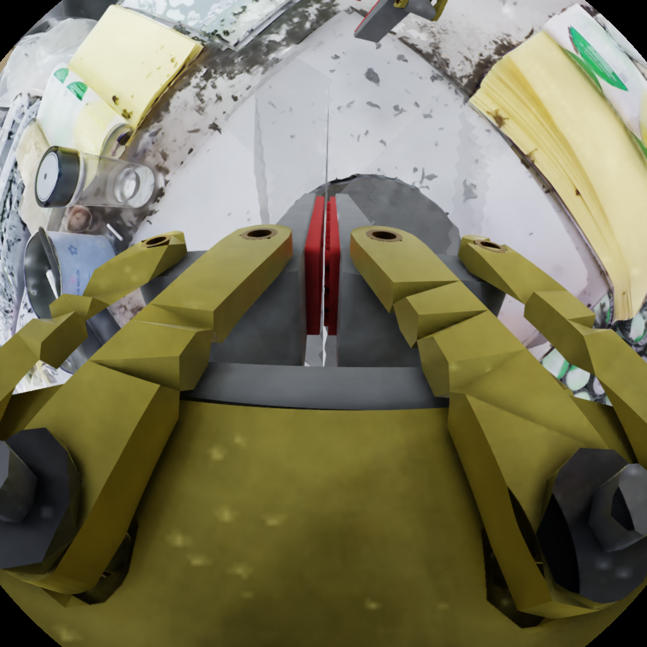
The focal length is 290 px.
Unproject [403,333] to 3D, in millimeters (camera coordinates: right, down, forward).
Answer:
(8, 1, 29)

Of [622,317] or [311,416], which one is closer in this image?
[311,416]

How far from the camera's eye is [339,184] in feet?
0.792

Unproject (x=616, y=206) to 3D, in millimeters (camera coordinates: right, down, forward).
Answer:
(425, -169, 232)

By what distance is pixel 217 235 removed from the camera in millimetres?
361

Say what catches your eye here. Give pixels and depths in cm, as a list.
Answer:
- pale yellow package (106, 94): 30.7 cm
- clear bottle (102, 187): 26.2 cm

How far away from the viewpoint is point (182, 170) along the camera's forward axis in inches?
13.48

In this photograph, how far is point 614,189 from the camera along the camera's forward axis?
0.739ft

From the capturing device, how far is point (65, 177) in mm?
197

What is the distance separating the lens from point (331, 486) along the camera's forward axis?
0.017m

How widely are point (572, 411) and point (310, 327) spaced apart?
54mm

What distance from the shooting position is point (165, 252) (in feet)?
0.135

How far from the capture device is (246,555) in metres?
0.013

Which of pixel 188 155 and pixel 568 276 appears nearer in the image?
pixel 568 276

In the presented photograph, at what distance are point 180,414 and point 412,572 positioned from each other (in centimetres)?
2.1

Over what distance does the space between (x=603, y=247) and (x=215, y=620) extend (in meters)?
0.500

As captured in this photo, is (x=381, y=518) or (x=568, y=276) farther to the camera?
(x=568, y=276)
